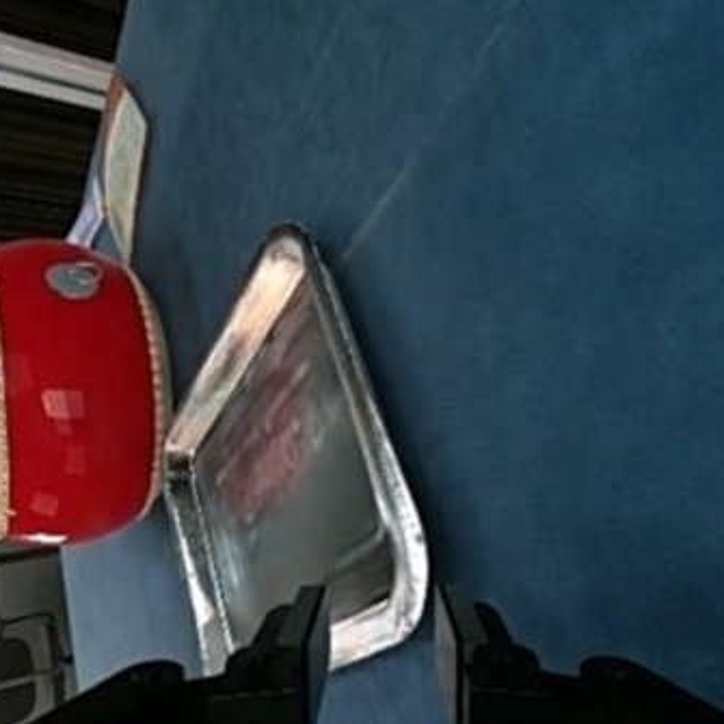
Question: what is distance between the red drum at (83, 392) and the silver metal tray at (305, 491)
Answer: About 19.3 centimeters

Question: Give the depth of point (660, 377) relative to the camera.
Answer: About 14.1 centimeters

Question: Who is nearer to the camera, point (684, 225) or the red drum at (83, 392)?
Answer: Point (684, 225)

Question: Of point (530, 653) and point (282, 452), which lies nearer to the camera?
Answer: Point (530, 653)

